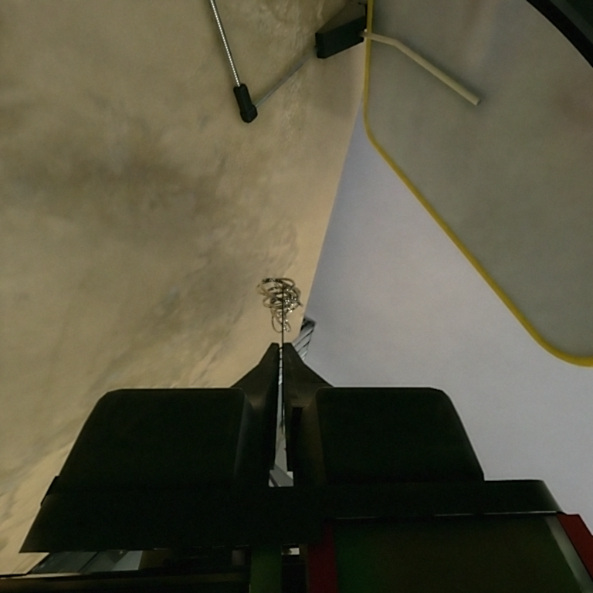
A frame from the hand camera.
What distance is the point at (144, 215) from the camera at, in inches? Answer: 6.1in
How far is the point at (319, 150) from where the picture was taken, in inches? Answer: 10.8in
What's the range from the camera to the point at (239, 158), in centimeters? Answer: 19.4cm
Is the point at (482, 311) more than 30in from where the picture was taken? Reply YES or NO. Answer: NO
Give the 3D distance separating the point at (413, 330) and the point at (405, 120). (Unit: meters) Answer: 0.303m
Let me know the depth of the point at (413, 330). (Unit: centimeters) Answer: 42.1cm
